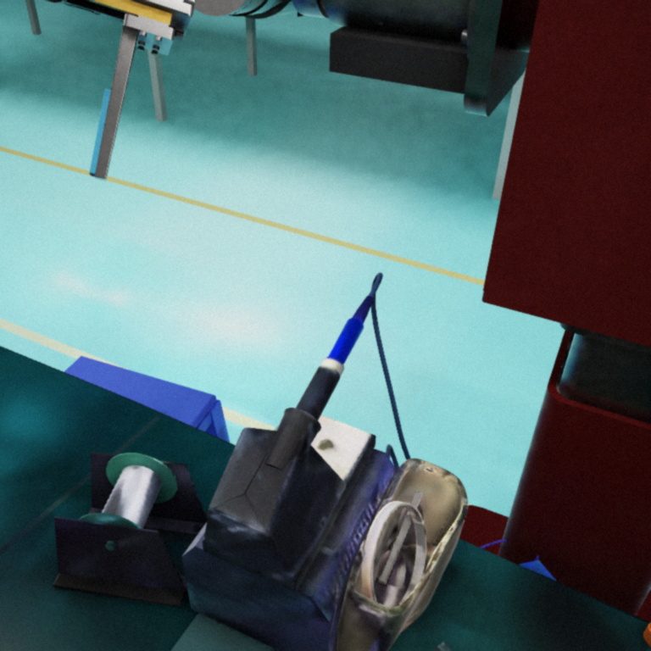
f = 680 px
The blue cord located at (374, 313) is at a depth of 61 centimeters.
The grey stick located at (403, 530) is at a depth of 55 centimeters.
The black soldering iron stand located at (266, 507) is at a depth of 45 centimeters.
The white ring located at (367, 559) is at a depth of 49 centimeters.
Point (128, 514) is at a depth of 54 centimeters.
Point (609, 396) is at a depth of 54 centimeters.
